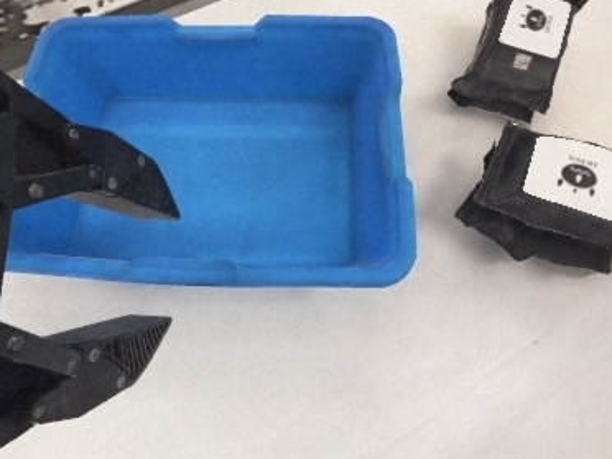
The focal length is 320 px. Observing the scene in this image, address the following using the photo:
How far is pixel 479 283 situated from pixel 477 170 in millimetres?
114

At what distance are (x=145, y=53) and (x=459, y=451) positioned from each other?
17.18 inches

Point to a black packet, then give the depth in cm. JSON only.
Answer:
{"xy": [517, 45], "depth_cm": 31.9}

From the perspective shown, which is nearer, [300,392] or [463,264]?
[300,392]

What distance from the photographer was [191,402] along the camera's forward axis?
0.832 feet

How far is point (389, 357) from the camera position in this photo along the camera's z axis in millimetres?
274

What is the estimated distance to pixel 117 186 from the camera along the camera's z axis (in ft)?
0.399

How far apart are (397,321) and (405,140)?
7.15 inches

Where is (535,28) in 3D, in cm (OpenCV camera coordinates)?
(20.9, -18.5, 32.1)

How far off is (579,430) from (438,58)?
1.210 feet

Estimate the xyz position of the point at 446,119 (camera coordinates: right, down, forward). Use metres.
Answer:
(0.144, -0.115, 0.355)

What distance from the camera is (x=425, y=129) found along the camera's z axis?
13.78 inches

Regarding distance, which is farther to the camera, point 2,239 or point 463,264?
point 463,264

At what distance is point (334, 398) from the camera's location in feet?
0.857

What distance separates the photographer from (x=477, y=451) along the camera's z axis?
0.256 meters

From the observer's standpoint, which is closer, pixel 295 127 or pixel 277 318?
pixel 277 318

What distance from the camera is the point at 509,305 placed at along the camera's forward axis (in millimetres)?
294

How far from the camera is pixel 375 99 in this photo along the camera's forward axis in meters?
0.289
